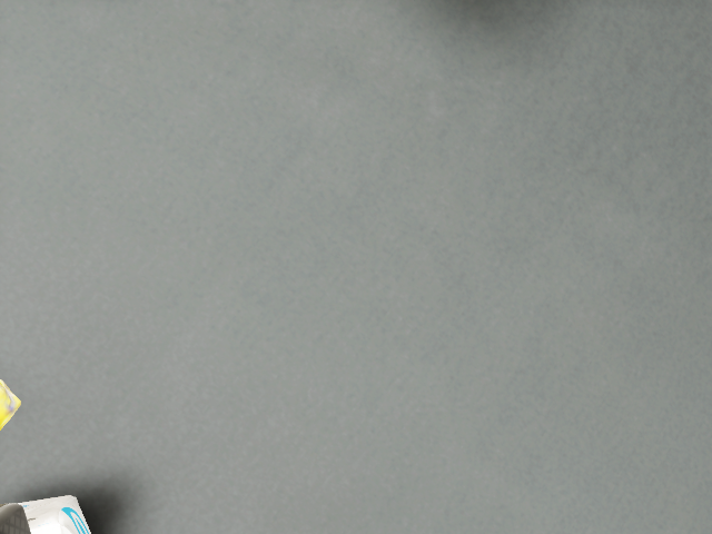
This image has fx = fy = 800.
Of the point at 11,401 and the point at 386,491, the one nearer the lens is the point at 11,401.
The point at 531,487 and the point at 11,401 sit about 0.16 metres from each other.
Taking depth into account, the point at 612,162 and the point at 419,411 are 0.11 metres apart.
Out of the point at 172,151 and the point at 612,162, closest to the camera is the point at 172,151.
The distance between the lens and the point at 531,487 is 0.25 metres.
